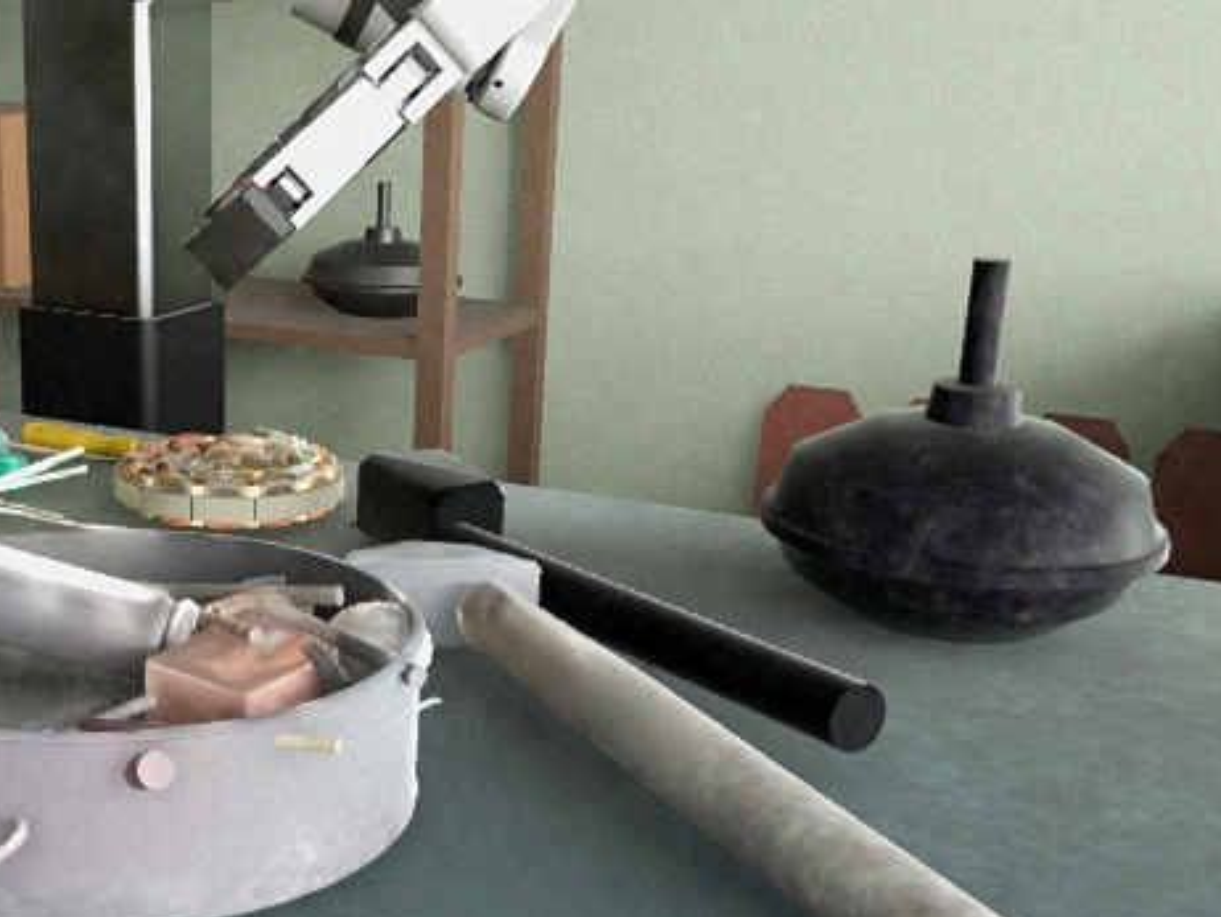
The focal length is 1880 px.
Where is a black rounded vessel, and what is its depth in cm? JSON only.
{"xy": [1021, 558], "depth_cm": 84.3}
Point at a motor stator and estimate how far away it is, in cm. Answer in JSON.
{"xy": [276, 487], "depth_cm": 104.3}
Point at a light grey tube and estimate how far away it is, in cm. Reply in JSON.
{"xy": [67, 614], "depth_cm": 68.3}
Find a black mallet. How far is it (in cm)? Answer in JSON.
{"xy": [471, 513], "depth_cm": 96.1}
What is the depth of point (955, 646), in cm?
89.7
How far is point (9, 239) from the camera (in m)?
2.674
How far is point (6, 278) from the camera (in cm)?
268.4
